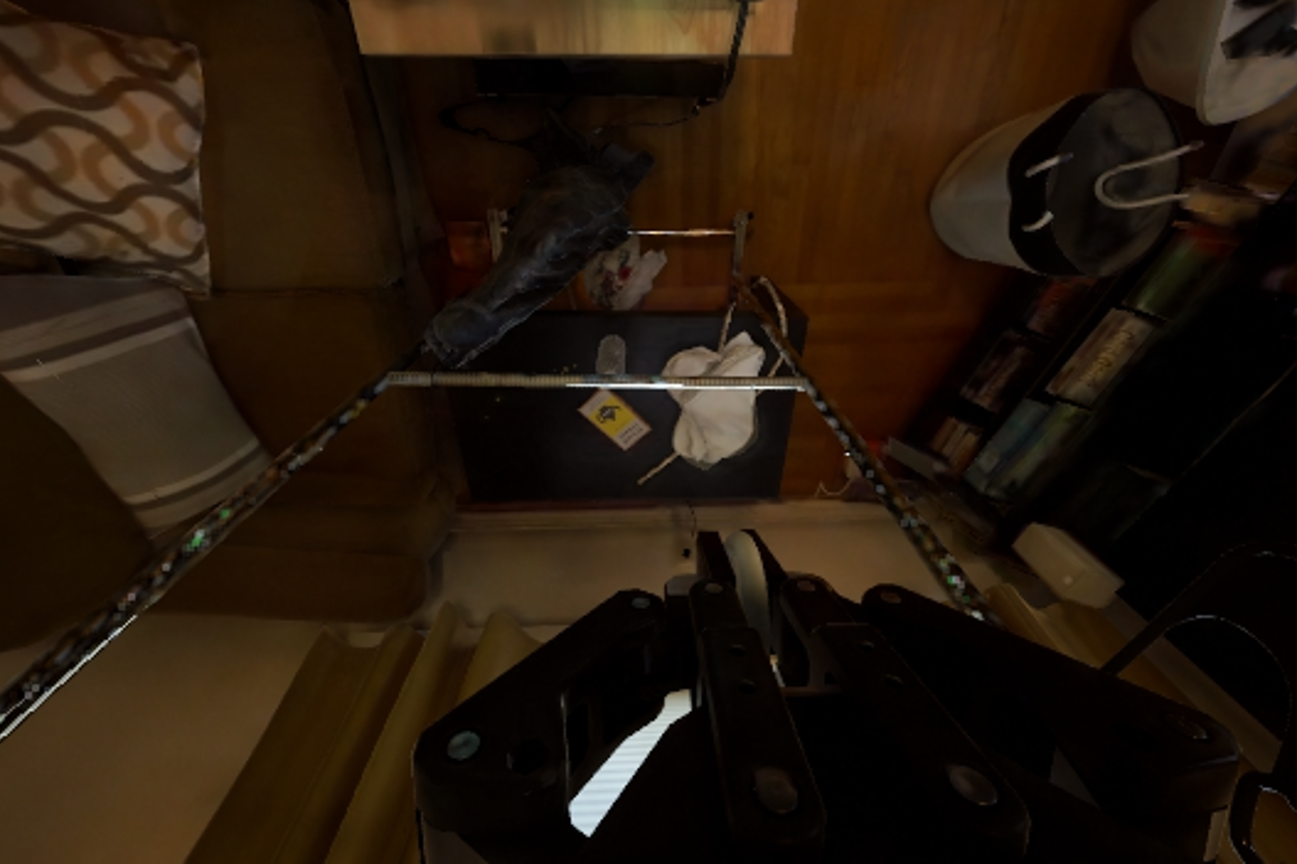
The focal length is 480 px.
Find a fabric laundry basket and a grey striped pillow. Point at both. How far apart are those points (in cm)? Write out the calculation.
Fabric laundry basket: at (1010, 200), depth ~ 117.5 cm
Grey striped pillow: at (158, 422), depth ~ 108.6 cm
Offset in the image plane ~ 206.5 cm
Depth offset = 117.5 - 108.6 = 8.9 cm
Straight-line distance = sqrt(offset in the image plane**2 + depth offset**2) = sqrt(206.5**2 + 8.9**2) = 206.7 cm
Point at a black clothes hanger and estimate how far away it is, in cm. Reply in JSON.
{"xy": [1295, 616], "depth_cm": 20.9}
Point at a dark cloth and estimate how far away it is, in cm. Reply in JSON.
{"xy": [557, 237], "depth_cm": 74.3}
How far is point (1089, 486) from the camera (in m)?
1.316
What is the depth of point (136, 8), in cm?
86.8
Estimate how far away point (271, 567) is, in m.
1.226
